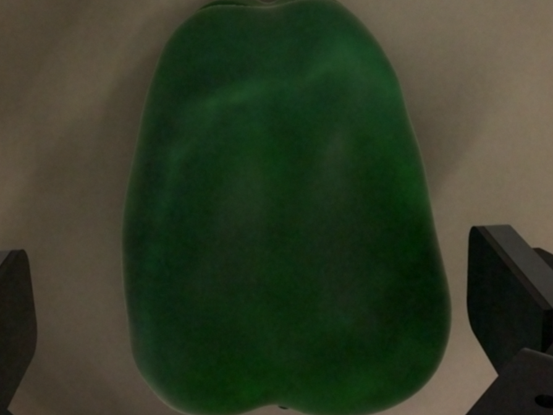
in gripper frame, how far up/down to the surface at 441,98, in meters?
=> Move the gripper 0.023 meters up.
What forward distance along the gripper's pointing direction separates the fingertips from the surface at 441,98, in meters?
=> 0.058 meters along the approach axis.
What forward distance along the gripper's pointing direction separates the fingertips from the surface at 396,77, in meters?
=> 0.009 meters along the approach axis.
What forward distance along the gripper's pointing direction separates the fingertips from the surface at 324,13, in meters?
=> 0.012 meters along the approach axis.
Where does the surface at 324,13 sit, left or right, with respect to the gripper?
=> Right, no doubt.
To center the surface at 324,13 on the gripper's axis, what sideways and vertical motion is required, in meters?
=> Go 0.015 meters to the right and 0.051 meters up.
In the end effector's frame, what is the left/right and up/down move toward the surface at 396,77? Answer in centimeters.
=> The alignment correction needed for the surface at 396,77 in the gripper's own frame is 3.0 centimeters to the right and 3.8 centimeters up.
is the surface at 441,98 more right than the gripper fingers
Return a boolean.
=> true
